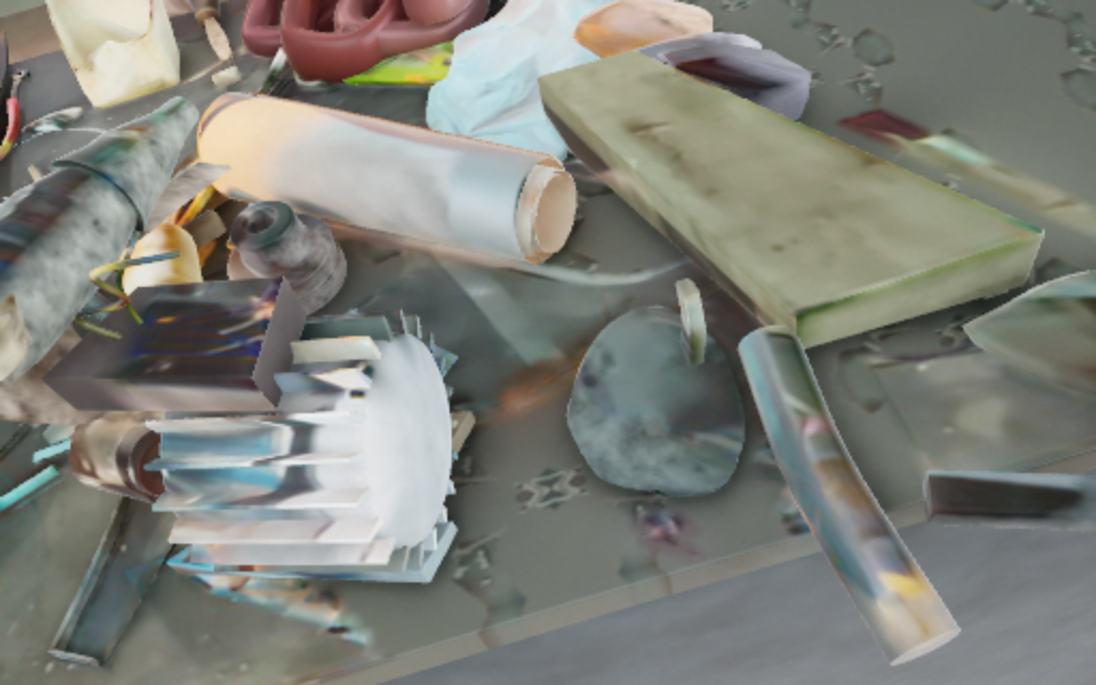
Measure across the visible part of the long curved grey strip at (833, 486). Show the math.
Physical span ≈ 20.4 cm
Edges: (749, 334), (925, 652)
Span in the image = √((925 - 749)² + (652 - 334)²) = 363 px
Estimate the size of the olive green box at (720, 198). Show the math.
Physical span ≈ 34.0 cm
Edges: (546, 122), (957, 303)
Span in the image = √((957 - 546)² + (303 - 122)²) = 449 px
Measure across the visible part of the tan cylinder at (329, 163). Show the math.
Physical span ≈ 30.6 cm
Edges: (197, 135), (573, 216)
Span in the image = √((573 - 197)² + (216 - 135)²) = 385 px
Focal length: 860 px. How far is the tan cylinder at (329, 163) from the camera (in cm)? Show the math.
Distance from the camera = focal length · physical span / span in the image = 860 · 30.6 / 385 = 68.4 cm
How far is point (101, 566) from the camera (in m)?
0.558
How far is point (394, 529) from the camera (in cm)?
44.9
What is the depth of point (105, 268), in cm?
40.1
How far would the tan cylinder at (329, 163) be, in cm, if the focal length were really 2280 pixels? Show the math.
Distance from the camera = focal length · physical span / span in the image = 2280 · 30.6 / 385 = 181.2 cm
